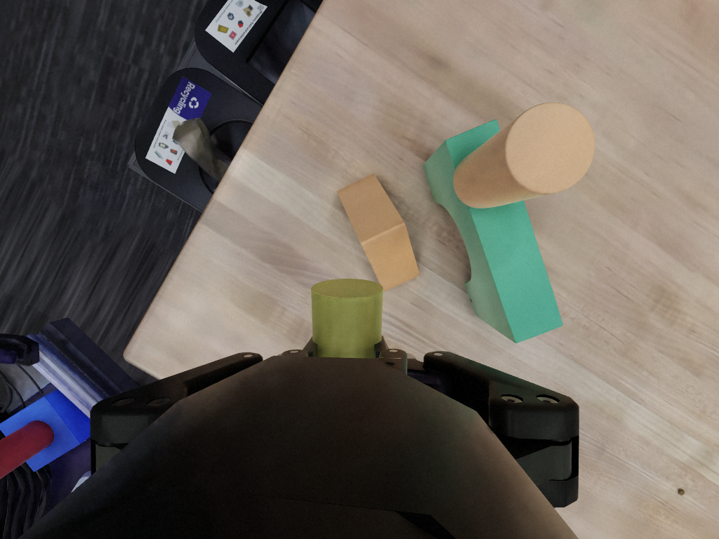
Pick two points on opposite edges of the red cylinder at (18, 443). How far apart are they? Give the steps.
True size ≈ 3.6 cm
Opposite edges: (11, 433), (29, 458)
Size in pixels = √((29 - 11)² + (458 - 433)²) = 31 px
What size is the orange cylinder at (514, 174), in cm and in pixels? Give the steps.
True size ≈ 7.3 cm
Opposite edges: (472, 207), (586, 119)
Size in pixels = √((586 - 472)² + (207 - 119)²) = 144 px
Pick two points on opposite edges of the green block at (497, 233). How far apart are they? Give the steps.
True size ≈ 4.7 cm
Opposite edges: (465, 244), (530, 223)
Size in pixels = √((530 - 465)² + (244 - 223)²) = 68 px
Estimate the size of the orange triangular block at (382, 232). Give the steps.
True size ≈ 10.2 cm
Opposite edges: (357, 181), (406, 282)
Size in pixels = √((406 - 357)² + (282 - 181)²) = 112 px
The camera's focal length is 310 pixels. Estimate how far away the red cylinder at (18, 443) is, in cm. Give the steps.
Depth = focal length · true size / size in pixels = 310 · 3.6 / 31 = 36.0 cm
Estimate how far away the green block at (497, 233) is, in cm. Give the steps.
Depth = focal length · true size / size in pixels = 310 · 4.7 / 68 = 21.4 cm
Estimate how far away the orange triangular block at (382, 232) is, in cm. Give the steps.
Depth = focal length · true size / size in pixels = 310 · 10.2 / 112 = 28.2 cm
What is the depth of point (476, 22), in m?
0.26
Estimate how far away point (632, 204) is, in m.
0.28
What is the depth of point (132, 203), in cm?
124.3
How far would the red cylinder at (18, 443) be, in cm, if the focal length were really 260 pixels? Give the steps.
Depth = focal length · true size / size in pixels = 260 · 3.6 / 31 = 30.2 cm
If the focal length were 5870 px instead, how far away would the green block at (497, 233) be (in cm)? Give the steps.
Depth = focal length · true size / size in pixels = 5870 · 4.7 / 68 = 405.7 cm
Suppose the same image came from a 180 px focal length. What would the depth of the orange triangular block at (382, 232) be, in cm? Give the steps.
Depth = focal length · true size / size in pixels = 180 · 10.2 / 112 = 16.4 cm
